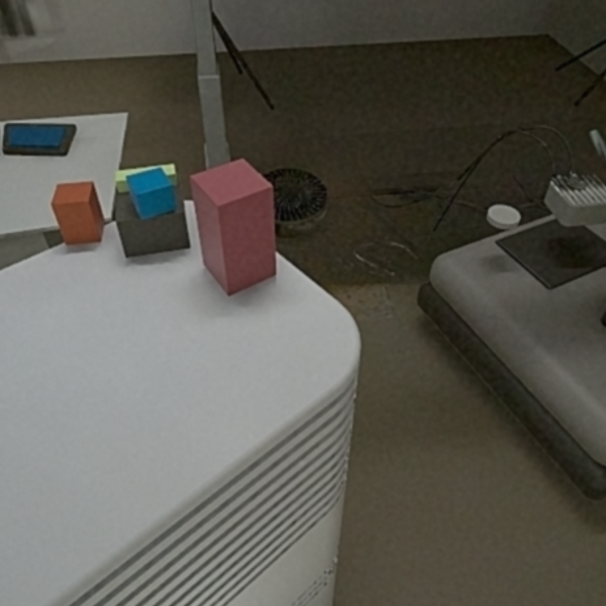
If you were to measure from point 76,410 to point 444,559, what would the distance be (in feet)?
2.33

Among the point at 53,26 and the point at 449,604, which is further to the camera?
the point at 53,26

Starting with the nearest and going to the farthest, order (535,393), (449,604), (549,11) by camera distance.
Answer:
(449,604) < (535,393) < (549,11)

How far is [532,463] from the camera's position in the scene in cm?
99.9

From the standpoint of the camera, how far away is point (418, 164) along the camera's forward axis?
5.438ft

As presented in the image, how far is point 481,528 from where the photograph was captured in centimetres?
92.6

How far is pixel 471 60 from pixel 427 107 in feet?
1.61

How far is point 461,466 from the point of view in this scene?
996mm

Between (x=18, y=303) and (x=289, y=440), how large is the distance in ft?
0.78

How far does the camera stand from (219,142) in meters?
1.32

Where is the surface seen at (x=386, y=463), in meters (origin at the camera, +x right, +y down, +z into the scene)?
(0.147, 0.277, 1.000)

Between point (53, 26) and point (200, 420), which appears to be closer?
point (200, 420)

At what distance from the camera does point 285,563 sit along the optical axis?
0.52m

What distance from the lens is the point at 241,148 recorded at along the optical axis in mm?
1715

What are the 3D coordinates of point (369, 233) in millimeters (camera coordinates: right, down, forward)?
(174, -183, 1431)

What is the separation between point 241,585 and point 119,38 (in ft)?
7.26

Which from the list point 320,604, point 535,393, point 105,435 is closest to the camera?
point 105,435

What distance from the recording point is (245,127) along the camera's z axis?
1806 mm

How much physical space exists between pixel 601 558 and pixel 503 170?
3.588 ft

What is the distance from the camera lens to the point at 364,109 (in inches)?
74.77

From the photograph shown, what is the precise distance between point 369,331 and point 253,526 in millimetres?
809

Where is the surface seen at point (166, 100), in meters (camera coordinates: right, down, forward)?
(-0.485, -0.727, 1.938)

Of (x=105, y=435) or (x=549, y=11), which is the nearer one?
(x=105, y=435)
